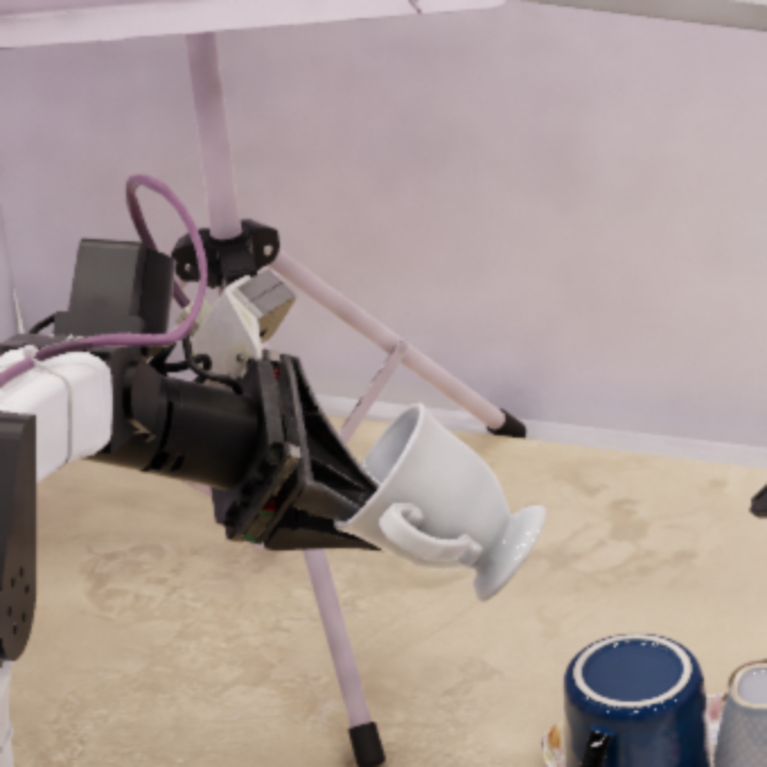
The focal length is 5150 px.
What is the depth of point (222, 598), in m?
3.274
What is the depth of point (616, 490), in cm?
335.5
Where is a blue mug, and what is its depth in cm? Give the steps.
Pixel: (632, 750)
Edges: (564, 739), (710, 733)
Apparent size = √((710 - 564)² + (739 - 733)²) = 146 px
Physical size ≈ 8.7 cm
Distance from the camera = focal length · physical size / apparent size = 5150 · 8.7 / 146 = 306.9 cm
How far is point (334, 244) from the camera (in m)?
3.407
